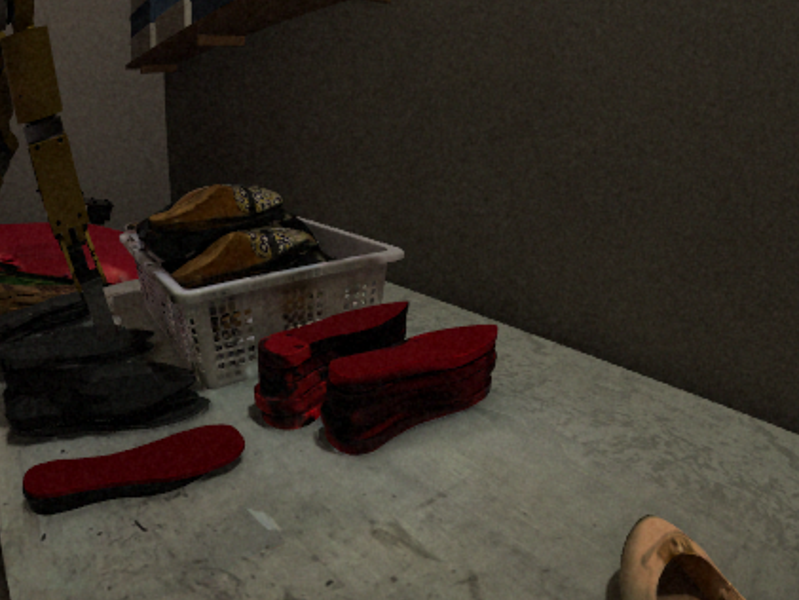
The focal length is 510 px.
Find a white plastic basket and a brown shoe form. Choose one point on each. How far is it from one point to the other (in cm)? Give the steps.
White plastic basket: pixel (272, 299), depth ≈ 64.4 cm
Brown shoe form: pixel (215, 202), depth ≈ 66.3 cm
Difference across the image ≈ 15.3 cm
Depth difference = 66.3 - 64.4 = 1.9 cm
Distance = sqrt(difference across the image^2 + depth difference^2) = sqrt(15.3^2 + 1.9^2) = 15.4 cm
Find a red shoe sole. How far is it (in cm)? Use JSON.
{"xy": [143, 462], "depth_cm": 46.5}
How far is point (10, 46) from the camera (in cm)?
36.7
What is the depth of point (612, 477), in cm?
44.5
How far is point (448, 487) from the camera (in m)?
0.457
